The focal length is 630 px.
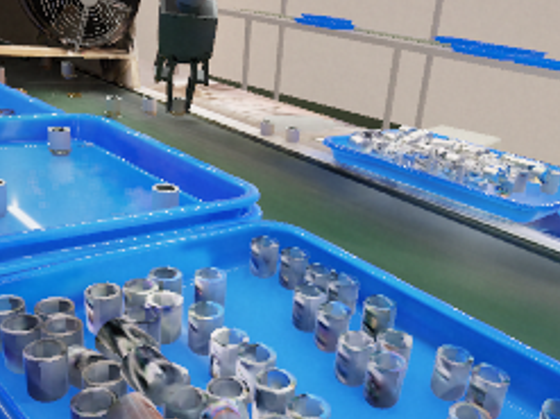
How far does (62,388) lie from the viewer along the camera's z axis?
1.252ft

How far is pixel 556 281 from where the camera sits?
2.080 ft

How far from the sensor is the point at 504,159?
3.079 ft

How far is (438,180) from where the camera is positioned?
811 millimetres

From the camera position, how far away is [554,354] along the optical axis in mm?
491

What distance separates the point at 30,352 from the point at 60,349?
0.016 m

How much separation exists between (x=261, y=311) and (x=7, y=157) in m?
0.425

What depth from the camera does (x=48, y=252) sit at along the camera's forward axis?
0.502 m

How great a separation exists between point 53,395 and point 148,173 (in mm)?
414

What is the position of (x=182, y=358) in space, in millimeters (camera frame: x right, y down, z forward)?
(-66, 105, 435)

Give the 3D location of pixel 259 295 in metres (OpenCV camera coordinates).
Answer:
(-0.015, 0.075, 0.529)

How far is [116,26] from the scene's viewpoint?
136.6 cm

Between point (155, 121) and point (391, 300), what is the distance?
2.524 feet

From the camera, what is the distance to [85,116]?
2.855 feet

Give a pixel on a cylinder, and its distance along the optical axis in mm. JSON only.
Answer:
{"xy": [205, 322], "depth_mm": 428}
